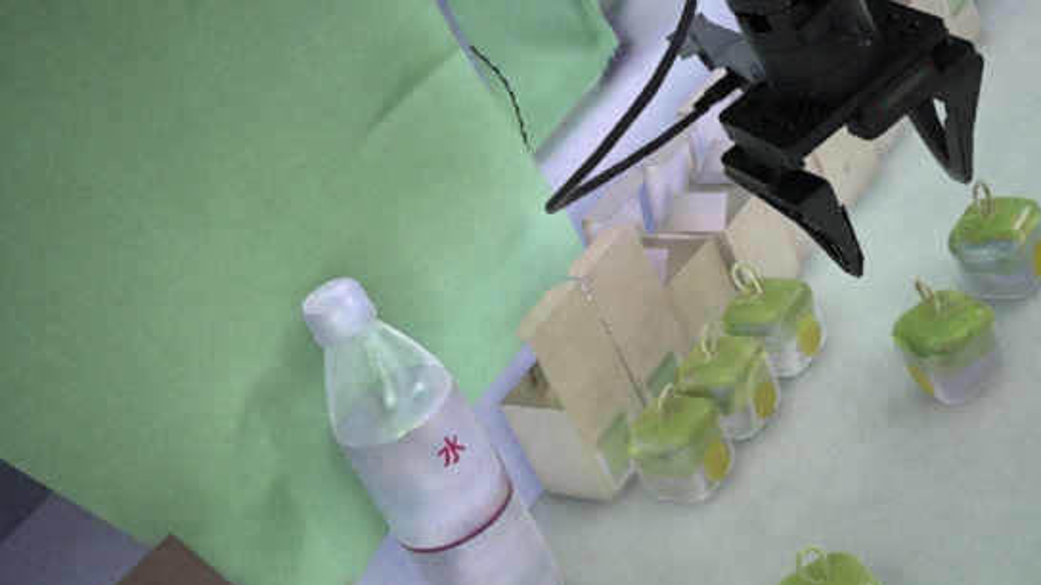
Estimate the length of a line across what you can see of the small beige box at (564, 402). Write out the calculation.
Physical size ~ 7.1 cm
Edge pixels: (512, 430), (627, 370)
Size in the image = sqrt((627 - 512)**2 + (430 - 370)**2) = 130 px
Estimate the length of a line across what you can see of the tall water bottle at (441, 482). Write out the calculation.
Physical size ~ 6.4 cm
Edge pixels: (385, 517), (495, 449)
Size in the image = sqrt((495 - 385)**2 + (517 - 449)**2) = 129 px
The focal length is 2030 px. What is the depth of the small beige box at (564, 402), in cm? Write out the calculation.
Depth = focal length * physical size / size in the image = 2030 * 7.1 / 130 = 110.9 cm
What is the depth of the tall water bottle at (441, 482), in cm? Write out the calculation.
Depth = focal length * physical size / size in the image = 2030 * 6.4 / 129 = 100.7 cm
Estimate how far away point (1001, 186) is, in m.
1.21
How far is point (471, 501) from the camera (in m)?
0.99
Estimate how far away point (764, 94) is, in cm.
98.2
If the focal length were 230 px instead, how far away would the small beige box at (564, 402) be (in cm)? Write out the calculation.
Depth = focal length * physical size / size in the image = 230 * 7.1 / 130 = 12.6 cm
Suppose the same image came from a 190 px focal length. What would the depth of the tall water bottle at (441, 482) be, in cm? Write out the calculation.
Depth = focal length * physical size / size in the image = 190 * 6.4 / 129 = 9.4 cm
